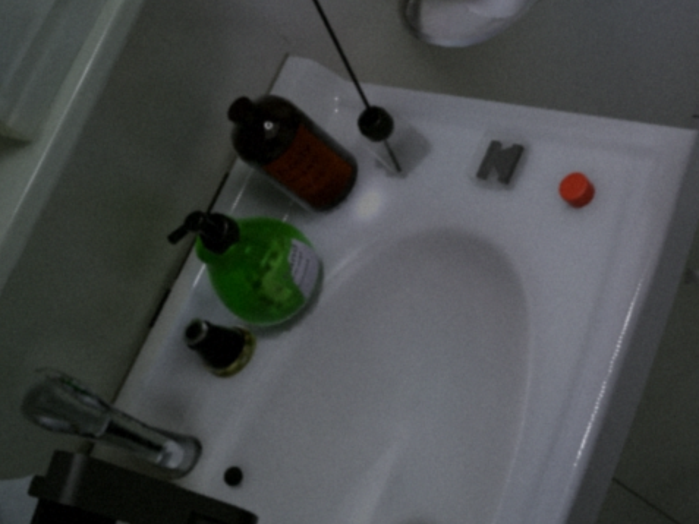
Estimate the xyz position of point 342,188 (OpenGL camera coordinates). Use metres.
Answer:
(-0.007, 0.075, -1.275)

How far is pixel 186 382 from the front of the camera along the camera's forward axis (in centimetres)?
129.0

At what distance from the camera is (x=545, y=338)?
1.08 m

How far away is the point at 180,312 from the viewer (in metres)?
1.29

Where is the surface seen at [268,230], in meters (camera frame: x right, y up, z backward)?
(-0.078, 0.031, -1.221)

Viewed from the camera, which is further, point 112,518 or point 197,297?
point 197,297

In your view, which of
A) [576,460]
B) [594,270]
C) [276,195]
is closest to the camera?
[576,460]

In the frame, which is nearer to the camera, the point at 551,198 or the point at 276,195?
the point at 551,198

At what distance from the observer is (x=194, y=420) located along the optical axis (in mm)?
1282

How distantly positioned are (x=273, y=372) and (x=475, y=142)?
0.30 meters

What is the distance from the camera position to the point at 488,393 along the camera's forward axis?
1.22 meters

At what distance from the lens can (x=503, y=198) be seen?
3.846 ft

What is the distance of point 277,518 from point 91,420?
28.3 centimetres

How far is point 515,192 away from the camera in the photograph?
116.7cm

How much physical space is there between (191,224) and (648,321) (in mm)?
424

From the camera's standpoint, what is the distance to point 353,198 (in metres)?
1.28

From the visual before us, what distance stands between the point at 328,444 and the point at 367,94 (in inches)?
14.47
